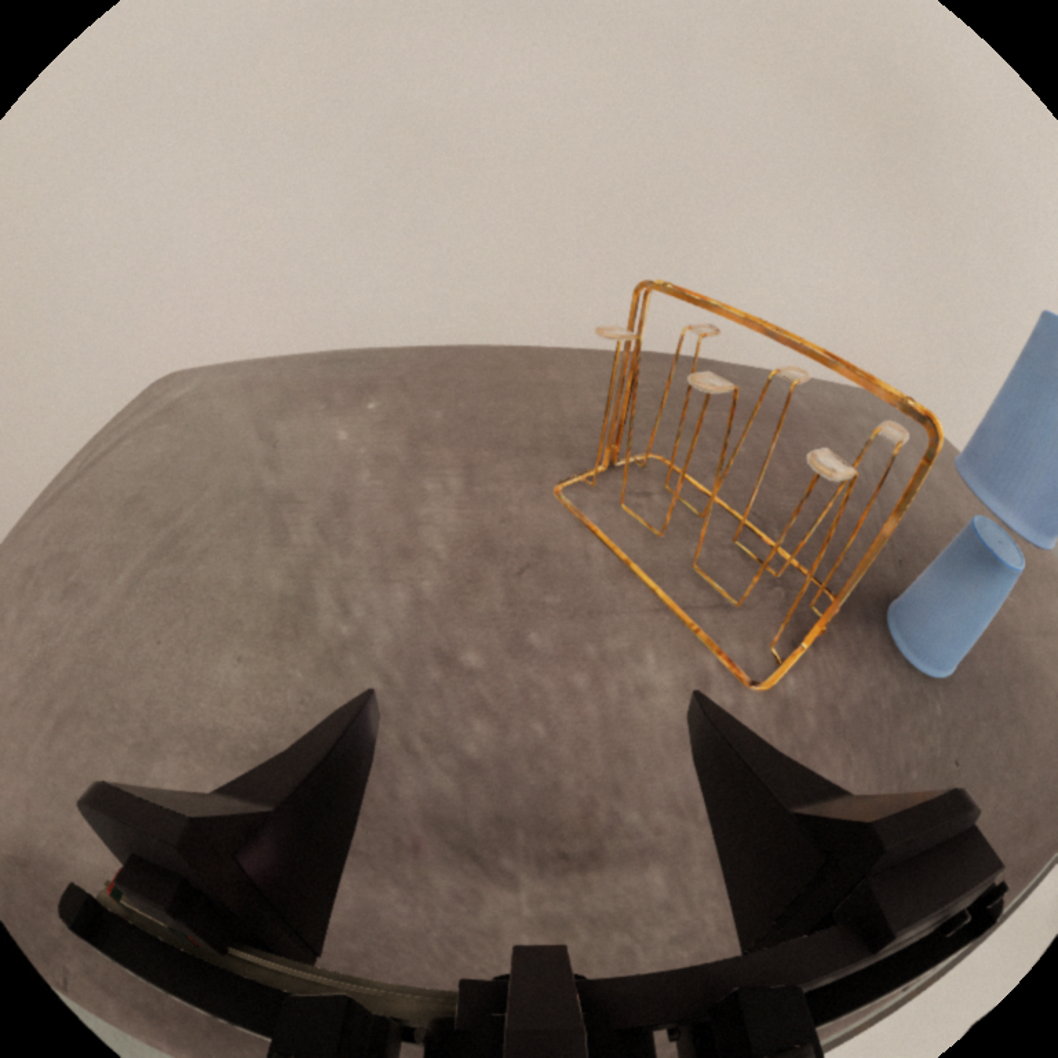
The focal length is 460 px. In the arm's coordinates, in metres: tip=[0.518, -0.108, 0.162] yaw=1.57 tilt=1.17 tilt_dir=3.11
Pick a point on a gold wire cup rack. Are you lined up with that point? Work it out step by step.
Gold wire cup rack: at (836, 466)
Where the gripper would land if lowered vertically: (518, 802)
Offset right in the picture ≈ 0.137 m
Offset up in the picture ≈ 0.092 m
Picture right, in the arm's axes = (cos(yaw), sin(yaw)) = (cos(1.57), sin(1.57)) = (0.001, 1.000)
Picture up, in the arm's axes = (-sin(yaw), cos(yaw)) = (-1.000, 0.001)
Move = offset right · picture right + offset up · picture up = 0.137 · (0.001, 1.000) + 0.092 · (-1.000, 0.001) = (-0.092, 0.137) m
Target = tip + move = (0.518, -0.108) + (-0.092, 0.137) = (0.426, 0.029) m
Length of the move = √((-0.092)² + 0.137²) = 0.165 m
Lined up (within 0.02 m)? 0.165 ≥ 0.02, so no
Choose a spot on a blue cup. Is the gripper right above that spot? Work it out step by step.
Blue cup: at (952, 594)
Where the gripper would land if lowered vertically: (518, 802)
Offset right in the picture ≈ 0.296 m
Offset up in the picture ≈ 0.077 m
Picture right, in the arm's axes = (cos(yaw), sin(yaw)) = (cos(1.57), sin(1.57)) = (0.001, 1.000)
Picture up, in the arm's axes = (-sin(yaw), cos(yaw)) = (-1.000, 0.001)
Move = offset right · picture right + offset up · picture up = 0.296 · (0.001, 1.000) + 0.077 · (-1.000, 0.001) = (-0.077, 0.296) m
Target = tip + move = (0.518, -0.108) + (-0.077, 0.296) = (0.441, 0.188) m
Length of the move = √((-0.077)² + 0.296²) = 0.306 m
Lined up (within 0.02 m)? 0.306 ≥ 0.02, so no
